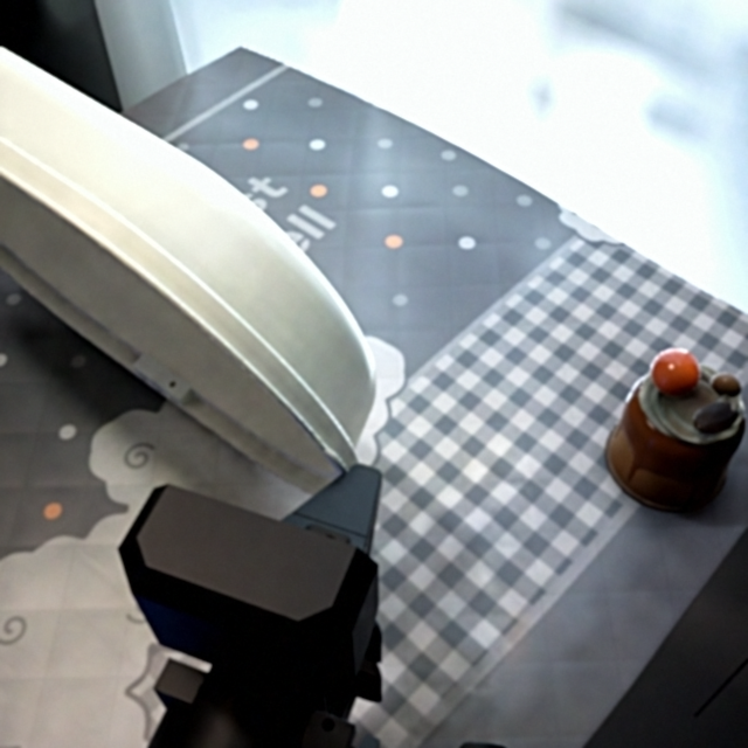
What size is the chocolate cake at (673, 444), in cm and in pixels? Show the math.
Actual size ≈ 7.6 cm
Opposite edges: (643, 505), (712, 368)
Size in the image = sqrt((712 - 643)^2 + (505 - 368)^2) = 153 px
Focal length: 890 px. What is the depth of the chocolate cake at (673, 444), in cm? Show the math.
Distance = focal length * actual size / size in the image = 890 * 7.6 / 153 = 44.2 cm
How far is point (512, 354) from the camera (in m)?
0.505
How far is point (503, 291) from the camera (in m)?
0.534
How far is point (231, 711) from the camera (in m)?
0.252
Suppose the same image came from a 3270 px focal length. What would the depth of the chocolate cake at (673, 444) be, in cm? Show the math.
Distance = focal length * actual size / size in the image = 3270 * 7.6 / 153 = 162.4 cm
